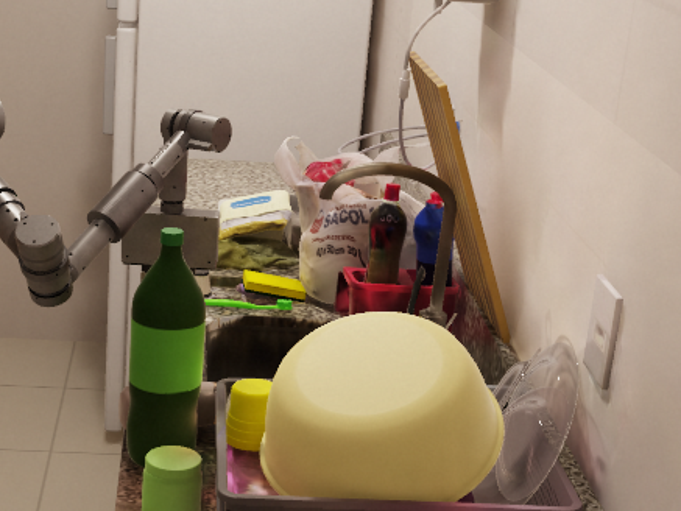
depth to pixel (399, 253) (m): 2.39
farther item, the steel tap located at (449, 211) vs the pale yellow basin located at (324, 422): steel tap
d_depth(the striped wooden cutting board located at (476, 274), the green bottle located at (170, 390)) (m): 0.42
